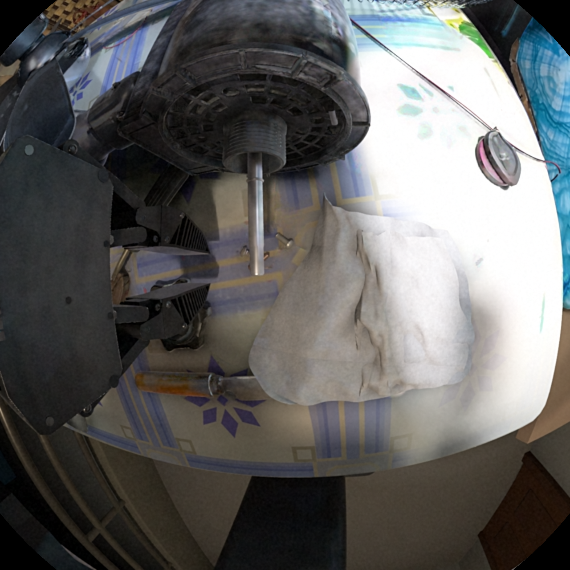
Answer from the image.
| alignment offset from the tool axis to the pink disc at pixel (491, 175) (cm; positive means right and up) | [+25.2, +8.7] |
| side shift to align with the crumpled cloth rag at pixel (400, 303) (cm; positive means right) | +15.4 |
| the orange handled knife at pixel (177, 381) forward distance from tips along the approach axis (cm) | 1.0 |
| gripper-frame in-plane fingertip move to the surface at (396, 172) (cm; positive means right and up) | [+15.7, +8.0] |
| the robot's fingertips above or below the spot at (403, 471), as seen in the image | above |
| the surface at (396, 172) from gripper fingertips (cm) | 17.8 |
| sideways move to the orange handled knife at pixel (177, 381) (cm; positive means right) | -3.3 |
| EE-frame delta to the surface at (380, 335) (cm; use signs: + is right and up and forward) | [+13.9, -4.8, +0.6] |
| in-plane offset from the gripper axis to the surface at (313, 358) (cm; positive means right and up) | [+9.0, -6.8] |
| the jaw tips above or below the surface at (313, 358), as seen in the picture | above |
